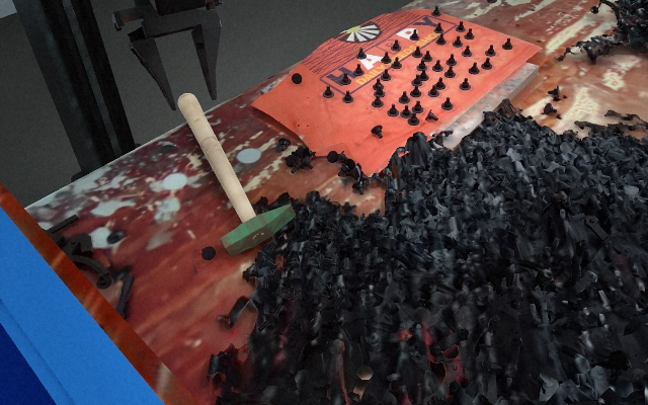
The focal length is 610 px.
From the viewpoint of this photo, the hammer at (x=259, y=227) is 57.9 centimetres away.
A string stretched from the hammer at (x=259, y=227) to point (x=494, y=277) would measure 21.9 centimetres.
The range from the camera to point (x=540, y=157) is 64.1 centimetres.
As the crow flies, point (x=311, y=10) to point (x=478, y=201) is 211.6 centimetres.
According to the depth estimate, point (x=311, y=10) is 255.1 centimetres from the camera.
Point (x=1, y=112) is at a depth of 208.5 centimetres.
